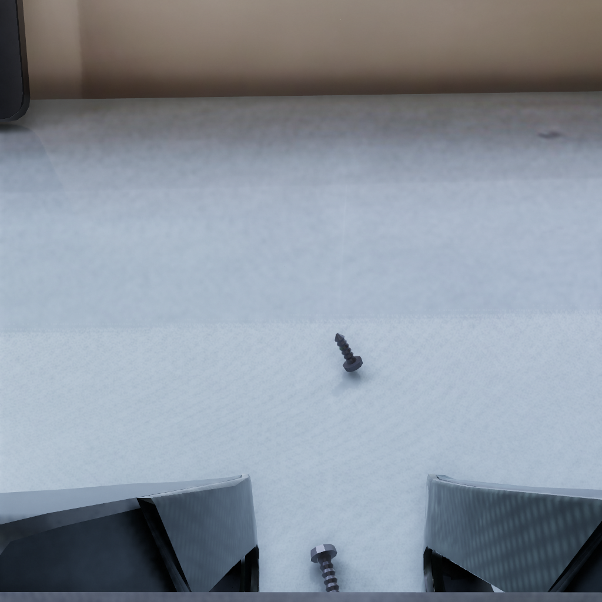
**fingers -> point (26, 68): lateral, vertical, depth?**
108 mm left, 96 mm up and 170 mm forward to reach point (26, 68).

**pointing at the small metal screw at pixel (330, 580): required horizontal and vertical move**
0 mm left and 13 mm down in the tool frame.

**Looking through the gripper camera, what's the vertical distance between the gripper's aim line and point (3, 74)?**
92 mm up relative to the gripper axis.

**How much further along its pointing direction must the tool tip go to reach the level of the small metal screw at pixel (330, 580)?**
Estimated 6 mm.

**What forward distance along the gripper's pointing direction separates the fingertips from point (23, 44)?**
168 mm or so.

**Please give the horizontal and the vertical move that line up the jaws with point (23, 44).**
Just 108 mm left and 104 mm up.

**What depth would a depth sensor at the camera report for point (3, 74)?**
It's about 248 mm away.

